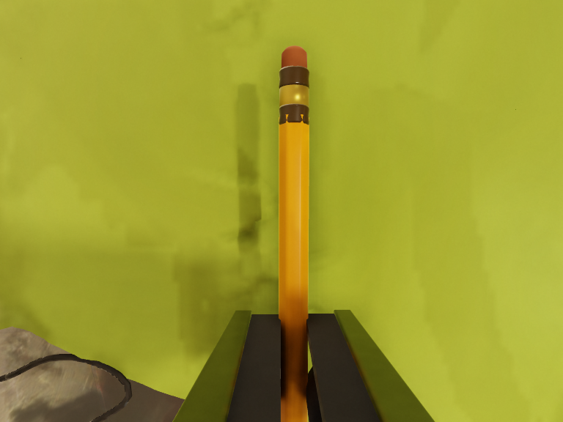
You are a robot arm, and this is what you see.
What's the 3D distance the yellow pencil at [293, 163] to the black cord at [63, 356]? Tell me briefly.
Just about 0.100 m.
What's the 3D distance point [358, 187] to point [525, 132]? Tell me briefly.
Just about 0.057 m.
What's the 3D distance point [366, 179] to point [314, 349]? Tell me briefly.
Just about 0.063 m.
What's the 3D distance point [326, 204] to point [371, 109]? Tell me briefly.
Just about 0.035 m.
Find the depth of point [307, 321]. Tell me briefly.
0.081 m.
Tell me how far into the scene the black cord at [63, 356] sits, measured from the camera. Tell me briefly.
Somewhere near 0.110 m.
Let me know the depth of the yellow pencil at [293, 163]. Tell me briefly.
0.078 m or so.
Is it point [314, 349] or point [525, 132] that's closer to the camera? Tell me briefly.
Going with point [314, 349].
